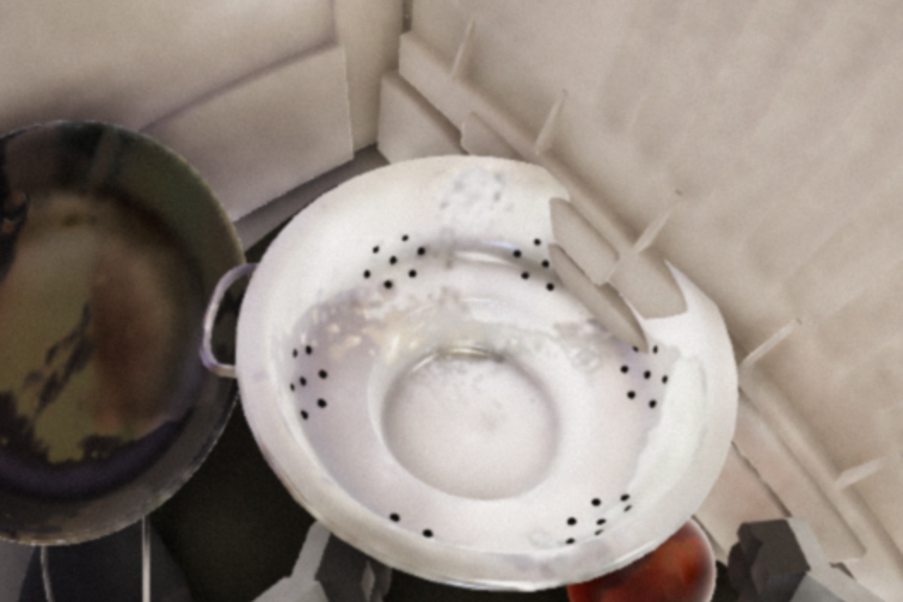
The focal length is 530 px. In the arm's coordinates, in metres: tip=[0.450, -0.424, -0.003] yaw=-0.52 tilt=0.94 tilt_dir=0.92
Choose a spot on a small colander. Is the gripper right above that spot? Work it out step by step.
Small colander: at (453, 370)
Spot straight below the gripper: (533, 554)
Error right in the image ≈ -0.025 m
Error up in the image ≈ 0.049 m
Image right, in the arm's axes = (cos(yaw), sin(yaw)) = (cos(-0.52), sin(-0.52)) = (0.868, -0.497)
Image up, in the arm's axes = (-sin(yaw), cos(yaw)) = (0.497, 0.868)
Move = error right · image right + error up · image up = -0.025 · (0.868, -0.497) + 0.049 · (0.497, 0.868) = (0.003, 0.055) m
New position = tip + move = (0.450, -0.424) + (0.003, 0.055) = (0.453, -0.369) m
Distance to move = √(0.003² + 0.055²) = 0.055 m
Lined up (within 0.02 m)? 0.055 ≥ 0.02, so no
